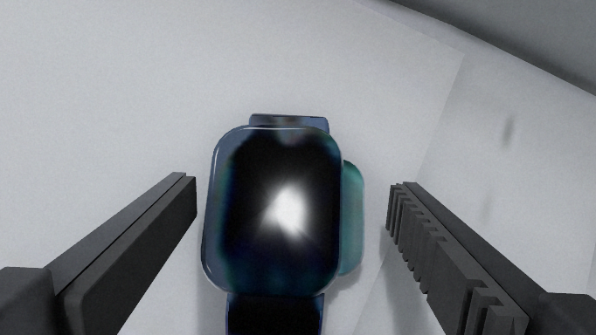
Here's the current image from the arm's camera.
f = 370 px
1. Verify: pixel (426, 244) has smaller depth from the camera than the smartwatch located at (274, 169).
Yep.
2. is pixel (440, 138) more distant from the lens than pixel (330, 221)
Yep.
3. How far does pixel (239, 263) lie from the point of view of this shot in centimetres? Roughly is fine.
It's roughly 9 centimeters from the lens.
